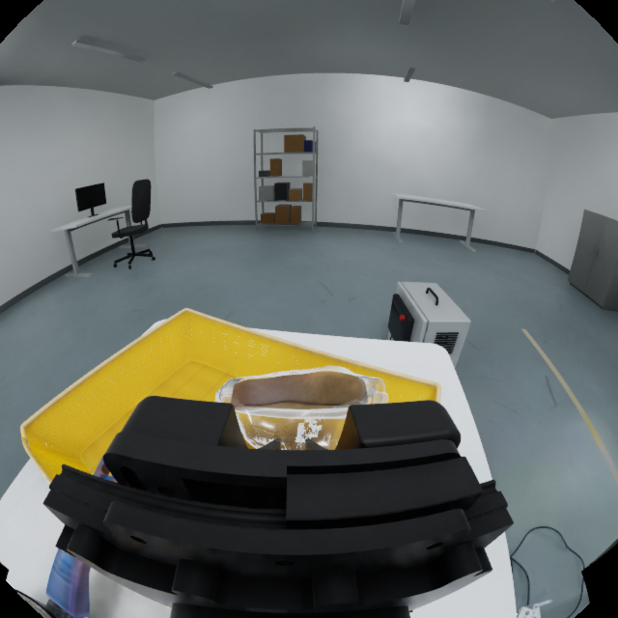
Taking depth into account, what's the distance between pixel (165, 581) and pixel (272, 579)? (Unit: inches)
0.7
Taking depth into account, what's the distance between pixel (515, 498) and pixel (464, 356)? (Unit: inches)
40.3
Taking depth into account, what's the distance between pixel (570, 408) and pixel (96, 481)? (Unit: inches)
80.2
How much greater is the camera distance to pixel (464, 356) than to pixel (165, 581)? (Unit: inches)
63.6
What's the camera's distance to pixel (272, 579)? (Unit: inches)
1.1
